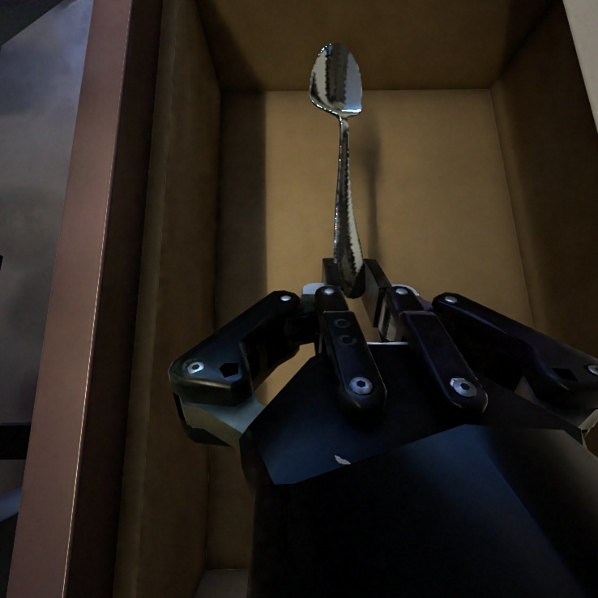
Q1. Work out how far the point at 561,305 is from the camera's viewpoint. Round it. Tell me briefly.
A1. Close to 22 cm.

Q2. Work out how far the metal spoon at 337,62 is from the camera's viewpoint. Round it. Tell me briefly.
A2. Close to 20 cm.

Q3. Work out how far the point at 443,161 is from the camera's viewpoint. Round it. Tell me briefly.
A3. Close to 27 cm.

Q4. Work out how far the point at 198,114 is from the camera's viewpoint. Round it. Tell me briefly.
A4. Close to 21 cm.

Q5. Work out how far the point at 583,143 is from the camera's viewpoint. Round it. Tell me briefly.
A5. Close to 20 cm.

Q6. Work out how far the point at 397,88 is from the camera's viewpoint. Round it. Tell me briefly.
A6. Close to 29 cm.

